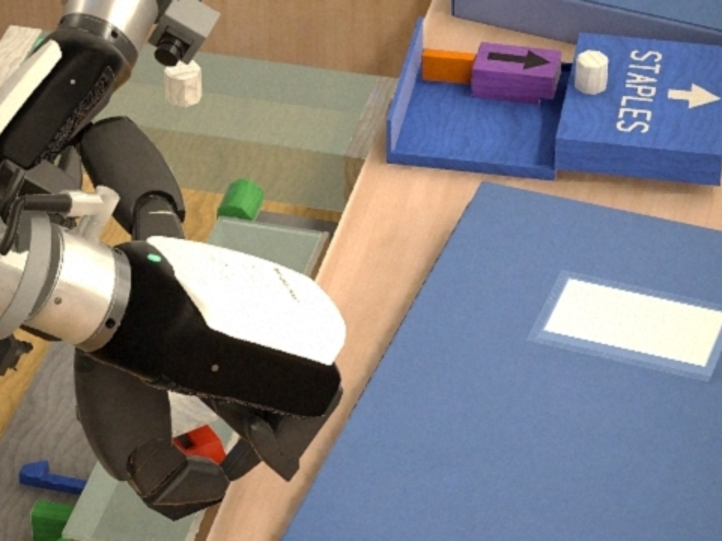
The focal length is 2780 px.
Q: In terms of distance from the camera, does the spot at [279, 29] exceed the spot at [83, 368]? (Y/N)
A: Y
Q: I'm trying to tell which is farther from the camera, the spot at [609, 421] or the spot at [53, 373].
A: the spot at [53, 373]
Q: Compare the spot at [333, 226] with the spot at [124, 280]: which one is closer to the camera?
A: the spot at [124, 280]
Q: Depth estimate for the purple block located at [513, 71], please.
A: 5.5 feet
Q: Report the depth value at the spot at [498, 104].
A: 5.5 feet
Q: Any idea how far the purple block located at [513, 71] is from the spot at [279, 29]?
A: 1.0 feet
